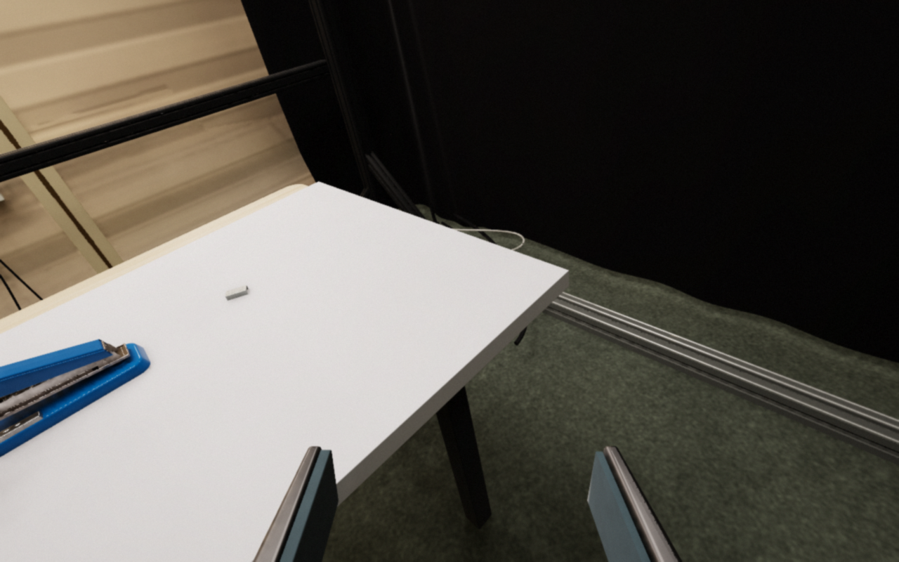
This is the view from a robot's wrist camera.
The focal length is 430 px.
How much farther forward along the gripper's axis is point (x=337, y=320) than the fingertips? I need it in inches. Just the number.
11.5
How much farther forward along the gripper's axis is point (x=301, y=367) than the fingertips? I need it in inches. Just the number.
9.2
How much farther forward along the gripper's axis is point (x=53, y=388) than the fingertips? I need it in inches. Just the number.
8.9
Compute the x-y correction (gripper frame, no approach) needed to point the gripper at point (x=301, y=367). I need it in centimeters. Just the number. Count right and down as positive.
-14.0, 12.0
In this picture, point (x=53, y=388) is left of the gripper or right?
left
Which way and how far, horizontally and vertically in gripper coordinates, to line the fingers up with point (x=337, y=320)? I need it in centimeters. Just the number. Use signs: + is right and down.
-11.9, 10.2
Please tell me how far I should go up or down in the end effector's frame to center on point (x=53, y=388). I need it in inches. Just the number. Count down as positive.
5.3
